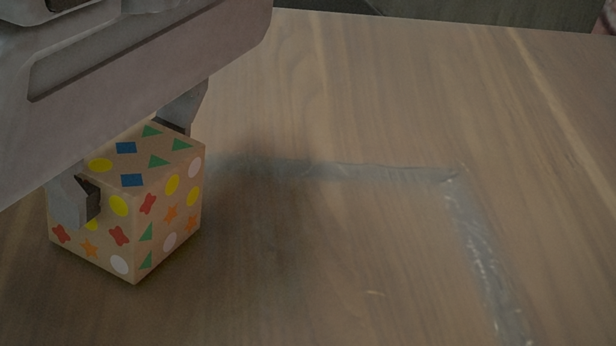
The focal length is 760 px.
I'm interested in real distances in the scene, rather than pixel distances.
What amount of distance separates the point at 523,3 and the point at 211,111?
5.479ft

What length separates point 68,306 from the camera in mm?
351

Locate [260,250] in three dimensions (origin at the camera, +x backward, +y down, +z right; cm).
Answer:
(-39.7, 4.0, -2.5)

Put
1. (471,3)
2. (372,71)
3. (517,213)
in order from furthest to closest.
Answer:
(471,3) > (372,71) > (517,213)

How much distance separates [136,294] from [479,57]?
35.5 cm

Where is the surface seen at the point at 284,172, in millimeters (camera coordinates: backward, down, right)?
(-451, 0, -14)

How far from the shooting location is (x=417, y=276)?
396 millimetres

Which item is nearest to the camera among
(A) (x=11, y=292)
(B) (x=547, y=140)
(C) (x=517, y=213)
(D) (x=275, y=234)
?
(A) (x=11, y=292)

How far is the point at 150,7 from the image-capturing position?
28.8cm

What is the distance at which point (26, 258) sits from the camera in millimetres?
371

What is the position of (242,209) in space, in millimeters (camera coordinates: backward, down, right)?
(-420, 20, -36)

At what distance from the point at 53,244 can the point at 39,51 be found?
0.16 metres

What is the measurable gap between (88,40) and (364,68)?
309mm

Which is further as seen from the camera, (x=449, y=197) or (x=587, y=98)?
(x=587, y=98)

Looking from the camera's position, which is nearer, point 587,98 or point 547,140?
point 547,140

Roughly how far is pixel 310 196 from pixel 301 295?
0.08 meters

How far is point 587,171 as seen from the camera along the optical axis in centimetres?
49.3

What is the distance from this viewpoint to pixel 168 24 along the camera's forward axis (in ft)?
1.06

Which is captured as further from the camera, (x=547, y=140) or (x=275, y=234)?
(x=547, y=140)

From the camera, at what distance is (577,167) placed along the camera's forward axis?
19.51 inches

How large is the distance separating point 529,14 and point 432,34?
1500 mm

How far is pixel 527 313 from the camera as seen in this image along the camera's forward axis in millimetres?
385

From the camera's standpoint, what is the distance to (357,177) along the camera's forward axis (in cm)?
45.7
